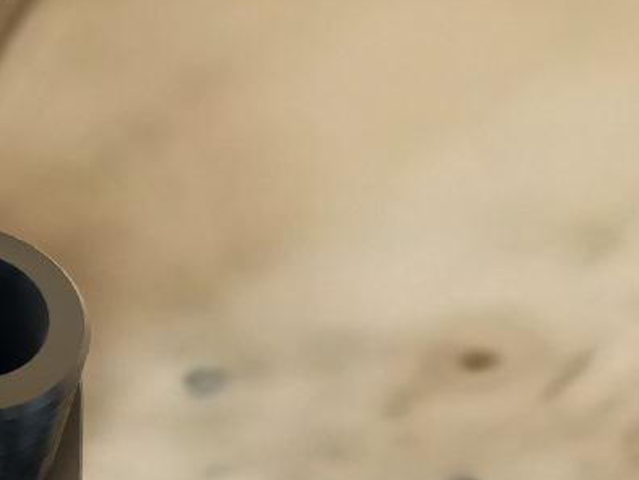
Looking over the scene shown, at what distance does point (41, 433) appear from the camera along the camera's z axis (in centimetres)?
10.1

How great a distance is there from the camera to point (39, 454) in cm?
10.3

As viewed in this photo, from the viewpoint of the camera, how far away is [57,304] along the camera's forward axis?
103 mm

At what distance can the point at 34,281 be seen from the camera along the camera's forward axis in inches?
4.07

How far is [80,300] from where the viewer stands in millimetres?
104

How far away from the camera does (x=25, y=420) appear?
0.317 ft

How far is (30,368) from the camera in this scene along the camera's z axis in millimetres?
97

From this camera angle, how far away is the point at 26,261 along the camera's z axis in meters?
0.104

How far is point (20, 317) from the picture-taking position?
10.7cm
